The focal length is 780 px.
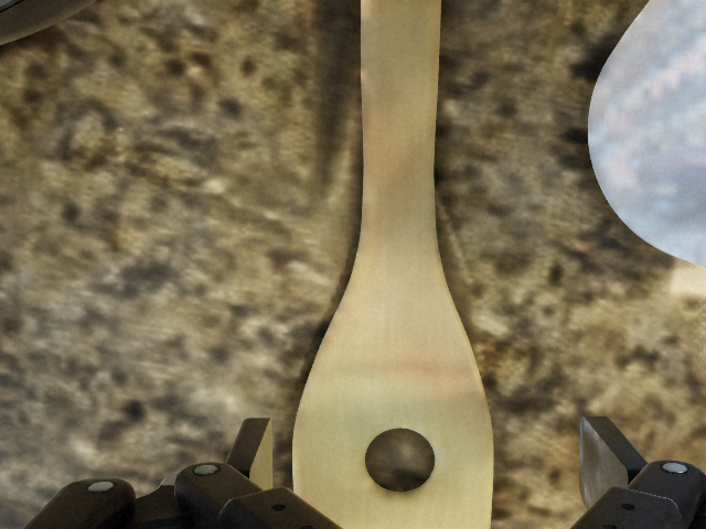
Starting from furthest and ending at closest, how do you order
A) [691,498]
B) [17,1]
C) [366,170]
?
[366,170] > [17,1] > [691,498]

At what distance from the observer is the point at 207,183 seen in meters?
0.238

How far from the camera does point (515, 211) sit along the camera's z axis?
0.236m

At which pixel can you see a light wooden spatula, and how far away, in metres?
[388, 334], 0.231 metres

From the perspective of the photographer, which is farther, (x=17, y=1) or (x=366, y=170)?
(x=366, y=170)

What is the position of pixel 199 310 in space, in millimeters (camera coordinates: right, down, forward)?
(-47, 14, 240)

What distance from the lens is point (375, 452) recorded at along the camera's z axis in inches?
9.42

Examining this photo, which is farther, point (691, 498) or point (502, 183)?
point (502, 183)

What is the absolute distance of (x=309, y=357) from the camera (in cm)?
23.9

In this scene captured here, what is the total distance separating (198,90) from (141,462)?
0.378 feet

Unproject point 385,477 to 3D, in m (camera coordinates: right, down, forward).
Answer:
(0.010, 0.066, 0.239)

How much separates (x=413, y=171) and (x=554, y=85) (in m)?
0.051

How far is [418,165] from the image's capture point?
9.03 inches

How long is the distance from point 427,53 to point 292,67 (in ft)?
0.135

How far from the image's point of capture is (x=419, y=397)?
0.765 ft

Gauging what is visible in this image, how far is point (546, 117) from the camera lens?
23.4cm

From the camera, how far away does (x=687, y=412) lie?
0.236 meters

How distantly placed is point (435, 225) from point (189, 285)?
77 millimetres
